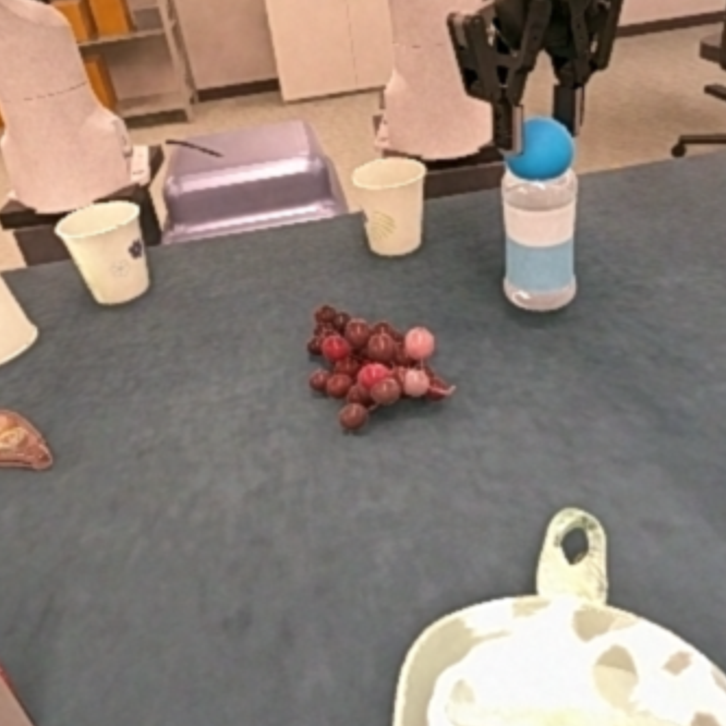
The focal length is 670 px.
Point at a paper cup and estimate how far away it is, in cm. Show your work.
Position in the image: (397, 232)
Edge pixels: (388, 159), (388, 254)
Span in the image = 254 - 159 = 95 px
Real span ≈ 10.2 cm
Depth = focal length × real span / span in the image = 670 × 10.2 / 95 = 71.9 cm
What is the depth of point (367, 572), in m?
0.370
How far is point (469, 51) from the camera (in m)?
0.422
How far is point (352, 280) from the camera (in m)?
0.650
